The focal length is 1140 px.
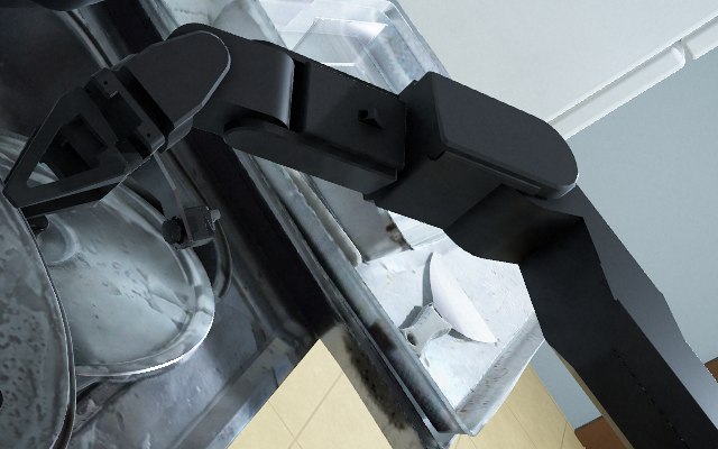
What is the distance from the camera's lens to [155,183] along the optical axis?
0.824 meters

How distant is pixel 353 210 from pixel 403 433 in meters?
0.215

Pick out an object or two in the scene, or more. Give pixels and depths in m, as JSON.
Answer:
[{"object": "metal scraper", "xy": [433, 321], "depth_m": 1.101}]

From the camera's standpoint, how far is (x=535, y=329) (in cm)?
133.1

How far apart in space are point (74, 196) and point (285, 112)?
0.562 feet

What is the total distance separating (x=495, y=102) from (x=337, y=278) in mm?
206

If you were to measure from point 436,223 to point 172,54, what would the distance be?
29.0 centimetres

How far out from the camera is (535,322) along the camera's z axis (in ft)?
4.484

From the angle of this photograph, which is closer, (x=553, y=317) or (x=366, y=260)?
(x=553, y=317)

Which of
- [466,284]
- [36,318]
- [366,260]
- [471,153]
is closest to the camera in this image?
[36,318]

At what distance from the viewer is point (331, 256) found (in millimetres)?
1001

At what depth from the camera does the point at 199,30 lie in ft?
2.751

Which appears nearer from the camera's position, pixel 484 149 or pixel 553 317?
pixel 484 149

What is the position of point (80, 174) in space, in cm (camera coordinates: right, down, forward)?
(-18.6, -3.3, 76.2)

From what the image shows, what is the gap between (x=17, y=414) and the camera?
2.195 ft

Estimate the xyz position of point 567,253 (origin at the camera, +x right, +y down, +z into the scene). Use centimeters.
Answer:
(18.5, 2.5, 101.8)

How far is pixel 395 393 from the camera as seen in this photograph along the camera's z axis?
1.008 meters

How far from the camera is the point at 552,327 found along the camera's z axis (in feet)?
3.345
